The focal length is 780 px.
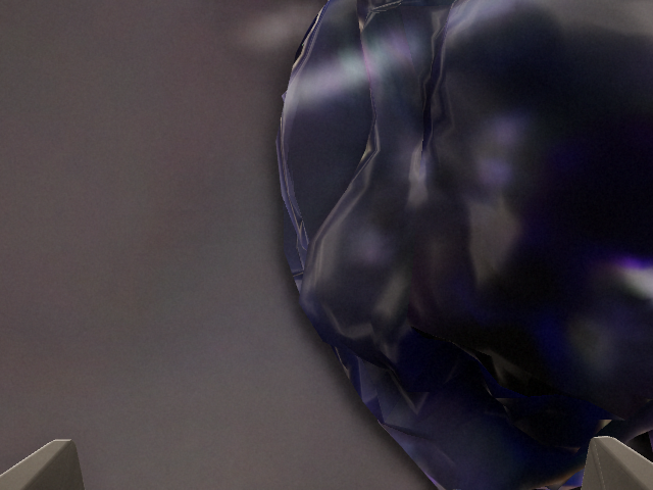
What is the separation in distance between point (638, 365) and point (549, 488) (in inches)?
1.42

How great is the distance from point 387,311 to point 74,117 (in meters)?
0.08

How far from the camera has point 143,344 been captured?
172 millimetres

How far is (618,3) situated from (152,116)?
103 mm

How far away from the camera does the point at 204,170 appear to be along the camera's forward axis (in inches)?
6.92

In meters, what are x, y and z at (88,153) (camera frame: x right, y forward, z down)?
(-0.052, 0.172, -0.020)

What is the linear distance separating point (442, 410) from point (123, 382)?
7.0 centimetres

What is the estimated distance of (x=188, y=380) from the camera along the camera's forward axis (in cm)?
17.3

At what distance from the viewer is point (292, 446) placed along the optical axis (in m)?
0.17

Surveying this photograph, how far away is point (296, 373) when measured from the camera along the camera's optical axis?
0.578 feet

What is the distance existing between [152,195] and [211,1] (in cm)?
4.6

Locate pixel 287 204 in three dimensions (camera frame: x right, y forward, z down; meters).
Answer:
(-0.009, 0.175, -0.009)

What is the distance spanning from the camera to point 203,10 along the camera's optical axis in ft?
0.58

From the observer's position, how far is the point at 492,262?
16.8 cm

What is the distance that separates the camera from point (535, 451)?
0.17 metres

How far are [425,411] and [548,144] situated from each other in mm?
63

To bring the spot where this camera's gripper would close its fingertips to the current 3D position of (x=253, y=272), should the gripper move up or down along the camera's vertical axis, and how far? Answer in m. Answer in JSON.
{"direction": "up", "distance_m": 0.026}

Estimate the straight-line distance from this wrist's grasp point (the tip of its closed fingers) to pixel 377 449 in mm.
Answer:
70

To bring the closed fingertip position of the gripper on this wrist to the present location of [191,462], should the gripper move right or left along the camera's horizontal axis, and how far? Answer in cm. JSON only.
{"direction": "left", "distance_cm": 3.0}

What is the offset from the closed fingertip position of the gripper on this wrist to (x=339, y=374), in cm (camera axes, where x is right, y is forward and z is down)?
(0.2, 6.8, -0.3)

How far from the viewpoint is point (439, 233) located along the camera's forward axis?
172 mm

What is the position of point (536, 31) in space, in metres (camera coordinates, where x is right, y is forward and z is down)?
(0.044, 0.163, -0.044)
